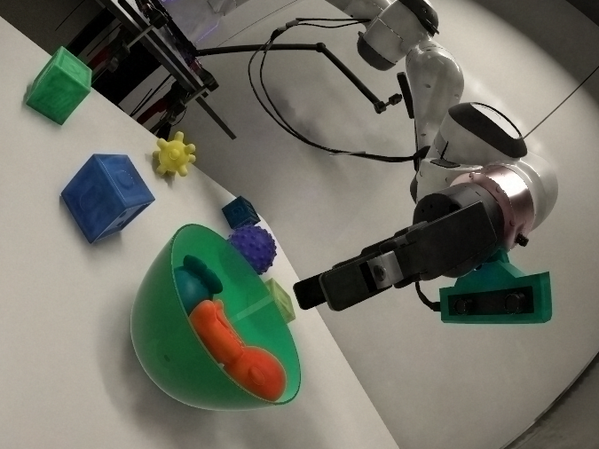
> Roughly how far is the point at column 51, row 154 from the dark blue block at column 240, row 208 in the actual scene in inches? A rough figure will do.
16
> Please report how much more distance separates the camera from the yellow spiky toy at column 170, row 159 than from the green cube at column 65, row 87. I need it in inches. A rough figure will do.
8
> Straight-line distance, the green cube at column 65, row 87 to the blue cube at column 119, row 190 in inches? A rough figure will do.
6
> How far is the blue cube at column 119, row 190 from me, looking through this camera in inches? A rough figure will do.
7
> How far from the camera would you say the dark blue block at column 240, row 208 is in inches? A rough figure will do.
23
